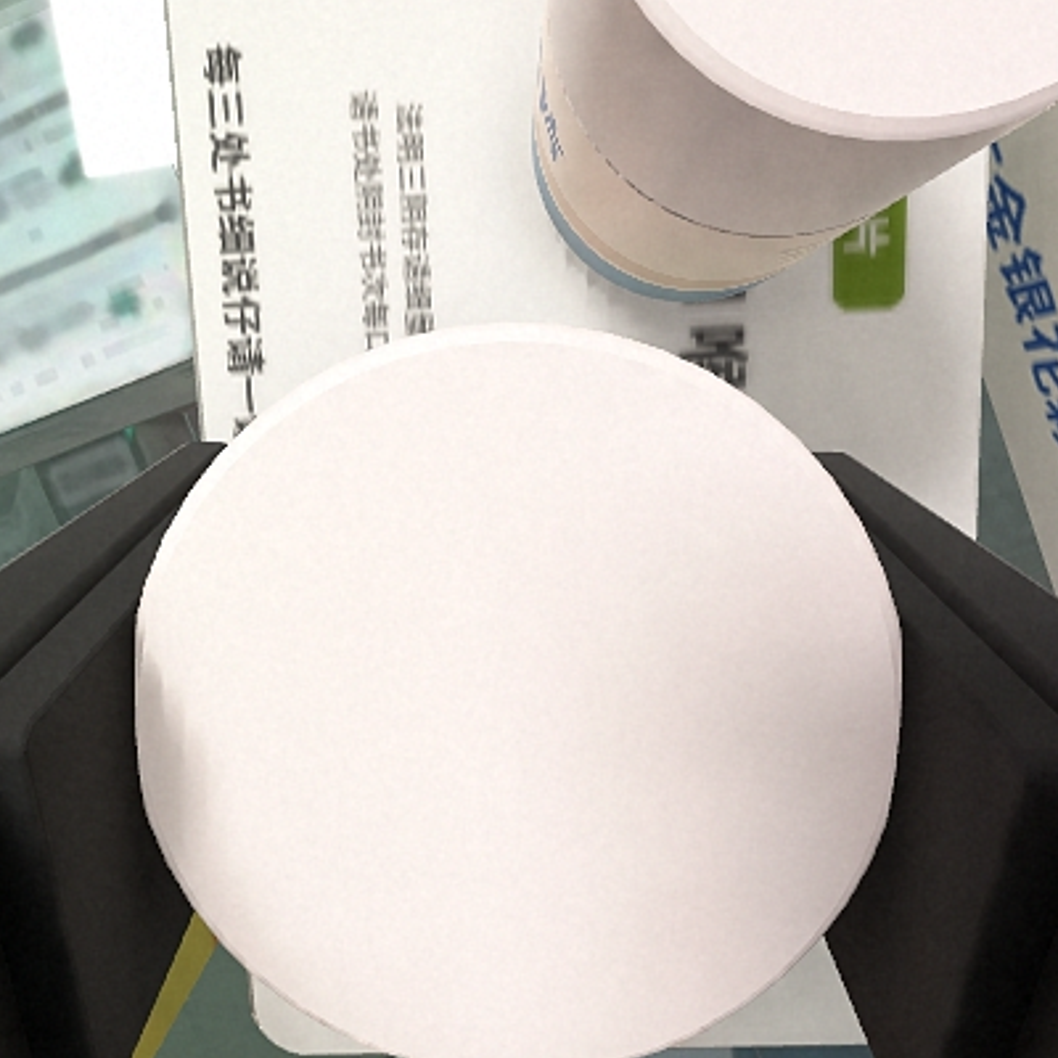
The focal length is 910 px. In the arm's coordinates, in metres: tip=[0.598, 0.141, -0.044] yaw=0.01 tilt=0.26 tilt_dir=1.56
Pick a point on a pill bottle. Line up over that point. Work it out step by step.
Pill bottle: pixel (673, 252)
Spot straight below the gripper: (506, 543)
Error right in the image ~ 0.016 m
Error up in the image ~ 0.031 m
Image right, in the arm's axes = (cos(yaw), sin(yaw)) = (cos(0.01), sin(0.01)) = (1.000, 0.010)
Image up, in the arm's axes = (-sin(yaw), cos(yaw)) = (-0.010, 1.000)
Move = error right * image right + error up * image up = 0.016 * (1.000, 0.010) + 0.031 * (-0.010, 1.000) = (0.016, 0.031) m
Goal = tip + move = (0.598, 0.141) + (0.016, 0.031) = (0.614, 0.172) m
Distance to move = sqrt(0.016**2 + 0.031**2) = 0.035 m
Lined up already (within 0.02 m)? 0.035 >= 0.02, so no
